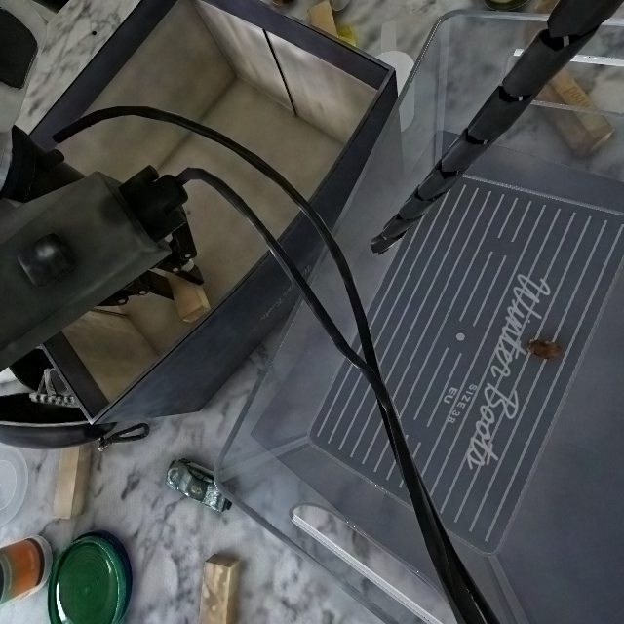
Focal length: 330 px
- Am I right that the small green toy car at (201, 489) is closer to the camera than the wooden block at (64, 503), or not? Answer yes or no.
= yes
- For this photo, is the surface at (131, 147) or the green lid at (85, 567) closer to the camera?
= green lid at (85, 567)
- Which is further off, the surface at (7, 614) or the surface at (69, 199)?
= surface at (7, 614)
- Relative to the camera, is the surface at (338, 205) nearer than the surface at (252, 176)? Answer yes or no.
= yes
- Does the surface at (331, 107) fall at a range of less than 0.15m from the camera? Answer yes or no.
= no
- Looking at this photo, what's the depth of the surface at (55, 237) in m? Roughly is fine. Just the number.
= 0.13
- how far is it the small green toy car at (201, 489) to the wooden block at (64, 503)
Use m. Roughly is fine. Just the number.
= 0.16
